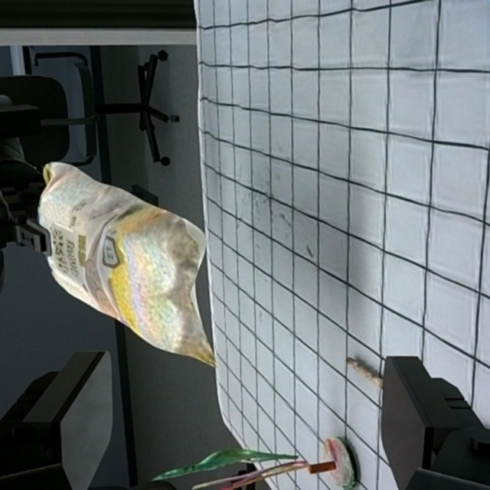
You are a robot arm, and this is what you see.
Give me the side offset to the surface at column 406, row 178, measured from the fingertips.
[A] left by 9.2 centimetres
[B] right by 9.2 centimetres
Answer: B
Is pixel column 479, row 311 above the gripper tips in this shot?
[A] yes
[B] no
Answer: A
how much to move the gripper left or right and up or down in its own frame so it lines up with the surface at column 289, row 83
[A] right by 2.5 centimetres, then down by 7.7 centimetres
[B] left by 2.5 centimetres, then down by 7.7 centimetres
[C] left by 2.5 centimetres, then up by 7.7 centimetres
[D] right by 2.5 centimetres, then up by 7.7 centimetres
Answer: D
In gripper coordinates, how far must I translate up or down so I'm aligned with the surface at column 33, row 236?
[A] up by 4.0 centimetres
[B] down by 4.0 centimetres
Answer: B
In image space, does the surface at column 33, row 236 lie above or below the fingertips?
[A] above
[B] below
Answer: A
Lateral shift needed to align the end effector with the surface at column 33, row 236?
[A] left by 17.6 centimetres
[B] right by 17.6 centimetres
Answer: A
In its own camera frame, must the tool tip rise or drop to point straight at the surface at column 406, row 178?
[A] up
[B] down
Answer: A
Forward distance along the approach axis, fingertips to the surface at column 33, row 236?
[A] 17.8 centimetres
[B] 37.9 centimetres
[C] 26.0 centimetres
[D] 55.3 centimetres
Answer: B
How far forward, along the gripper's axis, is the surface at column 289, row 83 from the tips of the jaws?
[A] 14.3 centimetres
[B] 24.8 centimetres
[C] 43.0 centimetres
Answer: C
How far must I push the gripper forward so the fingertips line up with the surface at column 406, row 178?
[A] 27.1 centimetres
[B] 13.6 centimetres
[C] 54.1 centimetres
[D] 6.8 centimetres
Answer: A
